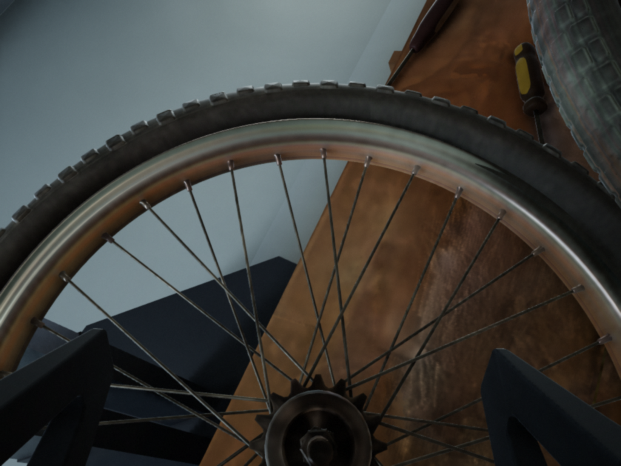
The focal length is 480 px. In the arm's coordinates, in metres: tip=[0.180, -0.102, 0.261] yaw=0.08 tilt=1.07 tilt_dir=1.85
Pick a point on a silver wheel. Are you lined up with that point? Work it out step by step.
Silver wheel: pixel (339, 425)
Going straight down, the gripper lands at: (420, 461)
Gap right in the picture ≈ -0.027 m
Gap up in the picture ≈ 0.006 m
Picture right, in the arm's axes = (cos(yaw), sin(yaw)) = (cos(0.08), sin(0.08)) = (0.997, 0.080)
Picture up, in the arm's axes = (-sin(yaw), cos(yaw)) = (-0.080, 0.997)
Move = gap right × picture right + gap up × picture up = -0.027 × (0.997, 0.080) + 0.006 × (-0.080, 0.997) = (-0.027, 0.004) m
Target = tip + move = (0.180, -0.102) + (-0.027, 0.004) = (0.153, -0.098) m
Distance to move = √((-0.027)² + 0.004²) = 0.027 m
Lined up (within 0.02 m)? 0.027 ≥ 0.02, so no
